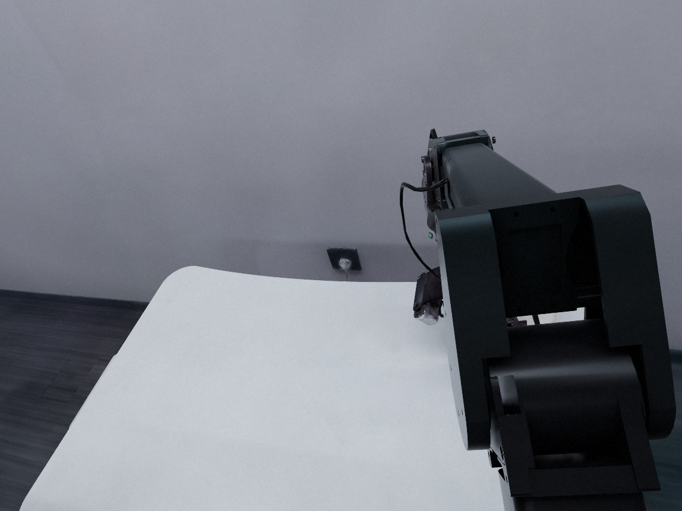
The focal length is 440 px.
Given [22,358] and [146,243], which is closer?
[146,243]

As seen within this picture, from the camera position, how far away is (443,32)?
72.6 cm

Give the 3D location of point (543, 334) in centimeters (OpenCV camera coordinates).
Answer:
(9.4, 3.7, 20.3)

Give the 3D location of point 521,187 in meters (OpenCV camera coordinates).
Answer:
(0.096, -0.036, 0.232)

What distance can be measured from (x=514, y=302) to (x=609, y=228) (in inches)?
2.11

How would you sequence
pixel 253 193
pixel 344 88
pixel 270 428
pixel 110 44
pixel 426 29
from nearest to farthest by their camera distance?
1. pixel 270 428
2. pixel 426 29
3. pixel 344 88
4. pixel 110 44
5. pixel 253 193

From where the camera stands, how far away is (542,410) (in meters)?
0.186

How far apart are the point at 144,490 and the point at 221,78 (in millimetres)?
745

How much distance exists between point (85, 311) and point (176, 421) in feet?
4.846

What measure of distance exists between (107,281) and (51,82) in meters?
0.853

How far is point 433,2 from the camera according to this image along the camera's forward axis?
2.288 feet

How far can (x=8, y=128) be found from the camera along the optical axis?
117.2 centimetres

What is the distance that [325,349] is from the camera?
0.646 meters

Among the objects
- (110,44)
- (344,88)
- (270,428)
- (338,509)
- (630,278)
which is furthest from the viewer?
(110,44)

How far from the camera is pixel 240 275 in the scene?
2.619 ft

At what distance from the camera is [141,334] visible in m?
0.748

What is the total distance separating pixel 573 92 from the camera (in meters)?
0.745

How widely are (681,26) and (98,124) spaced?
3.885 feet

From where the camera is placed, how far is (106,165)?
118.1 cm

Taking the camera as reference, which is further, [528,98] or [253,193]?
[253,193]

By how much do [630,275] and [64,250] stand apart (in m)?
1.788

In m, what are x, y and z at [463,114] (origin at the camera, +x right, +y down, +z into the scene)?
(0.230, -0.265, 0.822)
